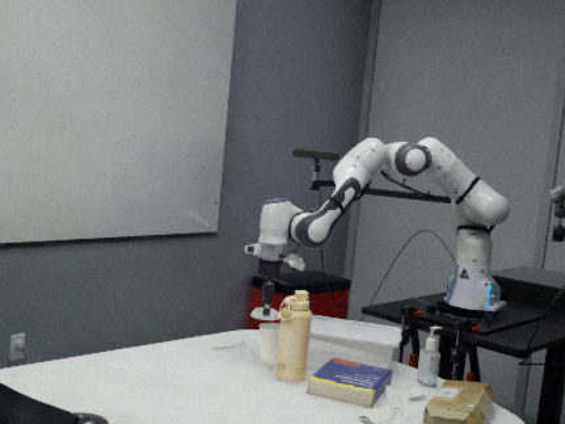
The estimated depth of the tan water bottle seen at [290, 357] from the camera is 2.20 m.
The blue book seen at [358, 383] is at a depth of 2.13 m.
The distance from the camera to the surface at [109, 297] is 3.53 m.
Measured from the camera, the farther of the brown cardboard box seen at [452, 412] and the clear pump bottle seen at [428, 356] is the clear pump bottle.
The camera sees the surface at [146, 385] at a depth of 2.07 m.
The depth of the surface at [98, 385] is 2.04 m.
Looking through the camera, the surface at [84, 357] is about 2.25 m away.
Depth comparison of the surface at [130, 412] and the surface at [447, 303]: the farther is the surface at [447, 303].
